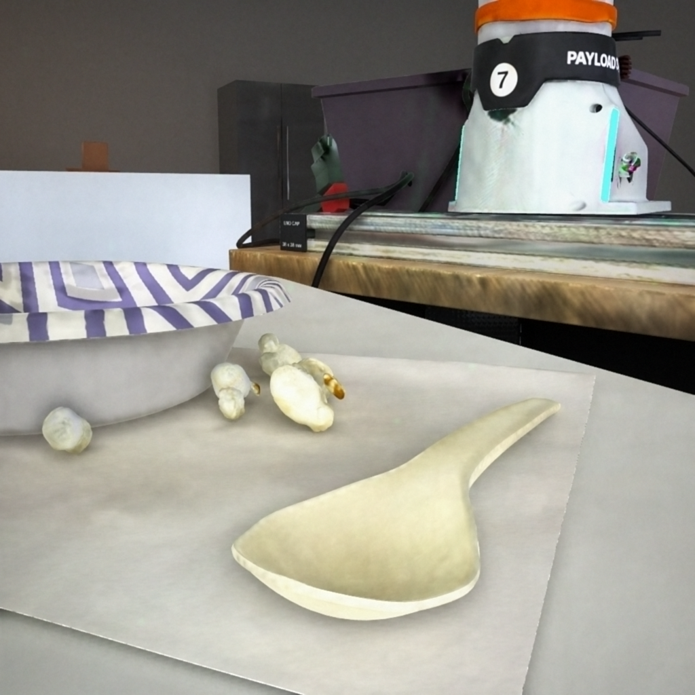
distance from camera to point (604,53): 59.0 centimeters
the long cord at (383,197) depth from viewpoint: 70.5 centimeters
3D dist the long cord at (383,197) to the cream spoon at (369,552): 60.5 centimeters
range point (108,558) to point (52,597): 1.4 centimeters
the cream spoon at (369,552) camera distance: 12.8 centimeters
